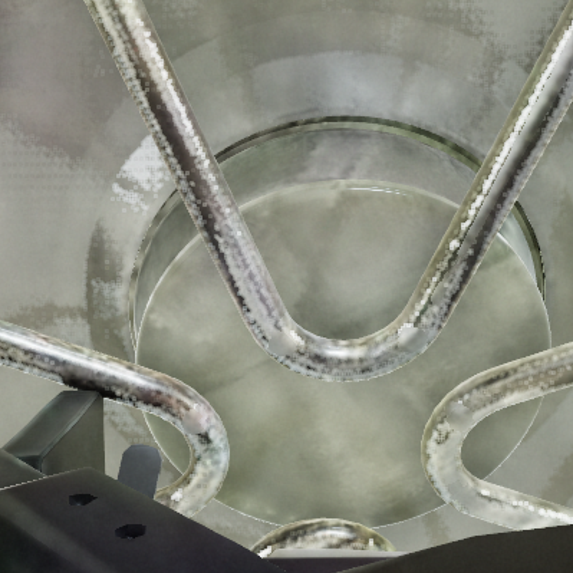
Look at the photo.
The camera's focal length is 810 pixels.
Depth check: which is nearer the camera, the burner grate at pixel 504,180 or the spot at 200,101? burner grate at pixel 504,180
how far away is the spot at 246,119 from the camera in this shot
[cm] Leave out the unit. 16.6
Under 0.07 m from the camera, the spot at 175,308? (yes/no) No.
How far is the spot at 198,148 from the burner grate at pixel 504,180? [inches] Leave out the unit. 1.8
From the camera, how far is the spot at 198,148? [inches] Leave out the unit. 4.6
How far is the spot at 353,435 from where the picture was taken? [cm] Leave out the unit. 17.4
